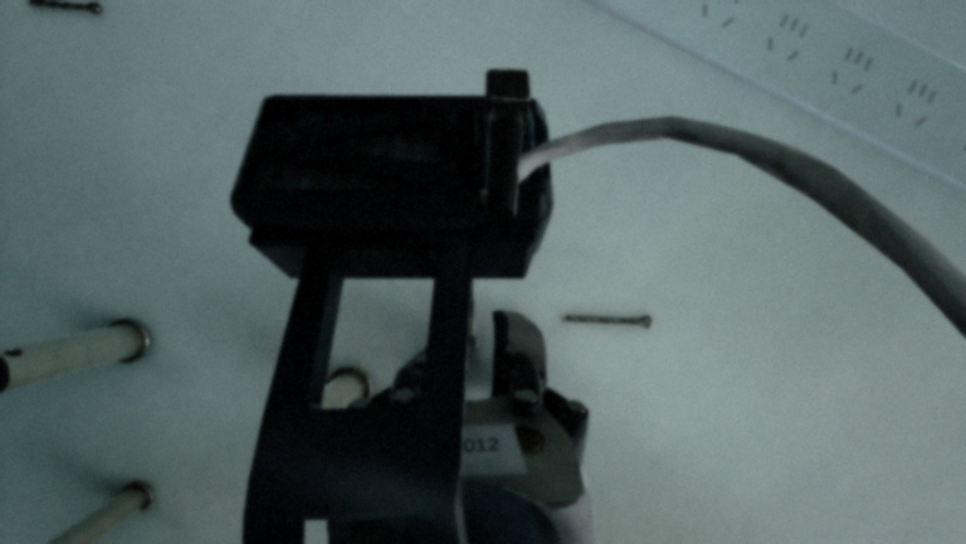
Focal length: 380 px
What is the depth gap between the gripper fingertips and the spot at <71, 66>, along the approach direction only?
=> 4.4 cm
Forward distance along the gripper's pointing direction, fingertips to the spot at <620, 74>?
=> 4.6 cm
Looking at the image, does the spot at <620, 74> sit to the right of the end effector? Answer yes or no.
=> yes
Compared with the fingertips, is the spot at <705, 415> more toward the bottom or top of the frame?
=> bottom
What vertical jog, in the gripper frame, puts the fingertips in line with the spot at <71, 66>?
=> 15.4 cm up
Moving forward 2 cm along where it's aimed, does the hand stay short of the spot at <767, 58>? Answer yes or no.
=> yes
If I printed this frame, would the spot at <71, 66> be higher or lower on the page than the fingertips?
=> higher
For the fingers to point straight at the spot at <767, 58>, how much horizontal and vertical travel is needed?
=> 17.0 cm to the right; 15.8 cm up
